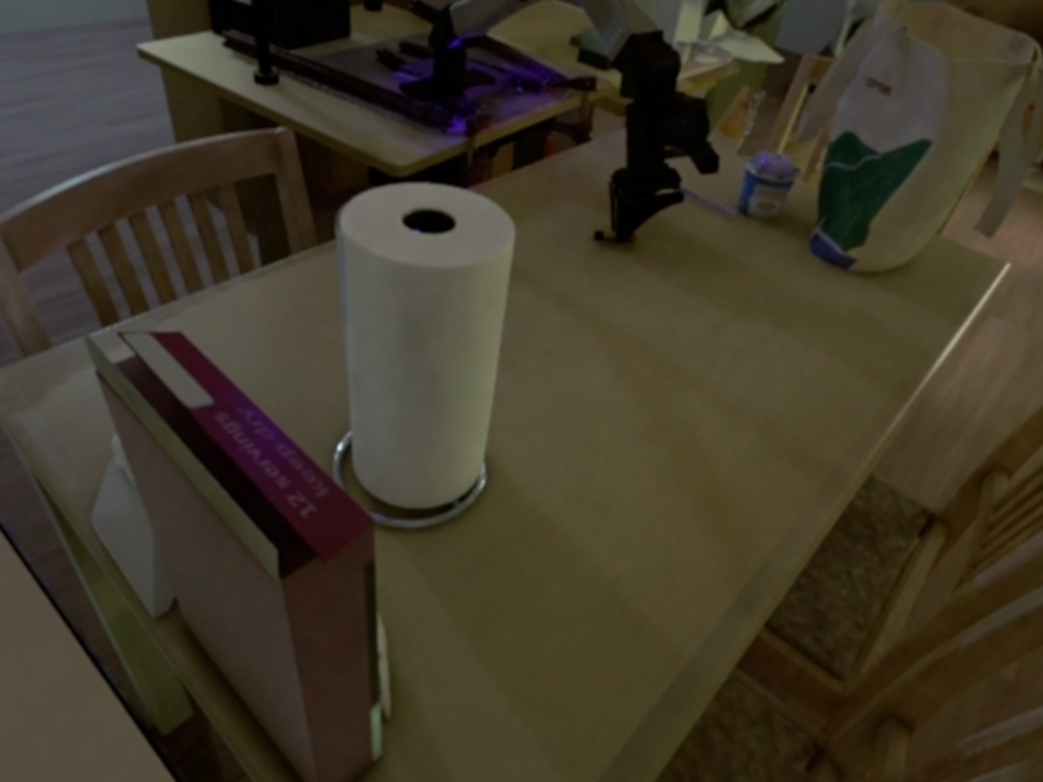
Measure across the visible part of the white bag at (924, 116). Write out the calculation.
True size ≈ 43.4 cm
Endpoints: (866, 270), (964, 11)
Size in pixels = √((964 - 866)² + (270 - 11)²) = 277 px
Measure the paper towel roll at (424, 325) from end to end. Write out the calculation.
True size ≈ 29.9 cm
Endpoints: (424, 183), (424, 507)
Size in pixels = 507 - 183 = 324 px
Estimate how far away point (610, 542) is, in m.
0.674
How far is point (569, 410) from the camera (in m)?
0.811
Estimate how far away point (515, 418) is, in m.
0.792
